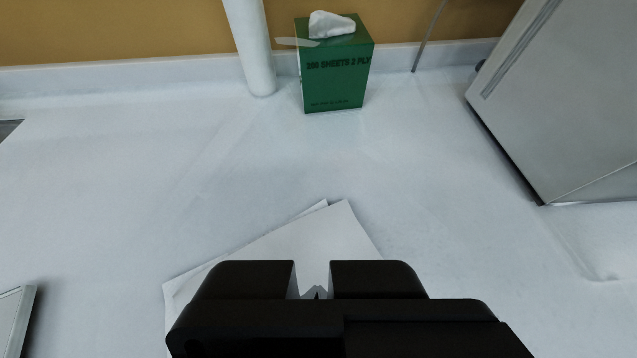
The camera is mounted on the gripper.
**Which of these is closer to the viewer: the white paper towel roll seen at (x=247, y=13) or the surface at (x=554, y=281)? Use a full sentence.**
Of the white paper towel roll seen at (x=247, y=13) and the surface at (x=554, y=281), nearest the camera position is the surface at (x=554, y=281).

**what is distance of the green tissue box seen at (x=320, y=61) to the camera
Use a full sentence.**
Judging by eye, the green tissue box seen at (x=320, y=61) is 32 cm from the camera.

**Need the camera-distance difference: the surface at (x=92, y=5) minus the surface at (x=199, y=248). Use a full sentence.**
Compared with the surface at (x=199, y=248), the surface at (x=92, y=5) is farther from the lens by 9 cm.

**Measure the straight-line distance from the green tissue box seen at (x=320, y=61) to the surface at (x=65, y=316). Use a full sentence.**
Taking depth into account, the green tissue box seen at (x=320, y=61) and the surface at (x=65, y=316) are 45 cm apart.

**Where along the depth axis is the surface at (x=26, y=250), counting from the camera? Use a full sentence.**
In this image, the depth of the surface at (x=26, y=250) is roughly 27 cm.

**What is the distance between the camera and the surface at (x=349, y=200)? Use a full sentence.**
Measured from the camera, the surface at (x=349, y=200) is 30 cm away.

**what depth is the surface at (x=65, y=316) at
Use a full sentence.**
The range from the camera to the surface at (x=65, y=316) is 23 cm.

